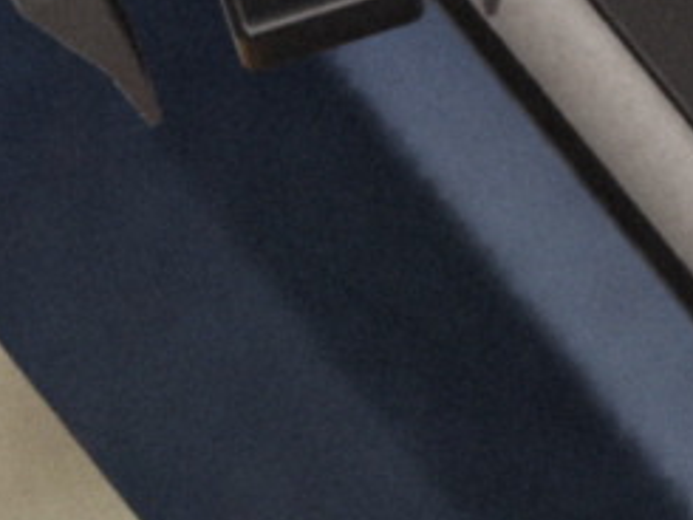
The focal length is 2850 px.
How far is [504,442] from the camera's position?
157.7cm

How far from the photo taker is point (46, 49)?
1583mm

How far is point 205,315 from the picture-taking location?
157.8cm

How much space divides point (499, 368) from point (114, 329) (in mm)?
214

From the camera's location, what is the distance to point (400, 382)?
5.177 ft

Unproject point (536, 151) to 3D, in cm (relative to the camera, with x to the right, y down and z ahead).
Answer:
(10.5, -6.1, 158.3)

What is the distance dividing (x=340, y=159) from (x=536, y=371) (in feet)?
0.52

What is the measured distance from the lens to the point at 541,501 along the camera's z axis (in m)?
1.58

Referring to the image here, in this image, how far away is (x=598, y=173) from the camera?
4.838 feet

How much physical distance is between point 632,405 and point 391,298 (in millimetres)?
146

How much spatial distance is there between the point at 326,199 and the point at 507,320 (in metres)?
0.12

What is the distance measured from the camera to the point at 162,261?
1.58 metres

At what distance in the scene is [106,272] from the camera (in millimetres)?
1578

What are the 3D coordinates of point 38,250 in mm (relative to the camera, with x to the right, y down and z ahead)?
(-171, -5, 1578)

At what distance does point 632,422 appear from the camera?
62.15 inches

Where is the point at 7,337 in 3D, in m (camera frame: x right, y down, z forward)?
(-0.188, 0.043, 1.577)
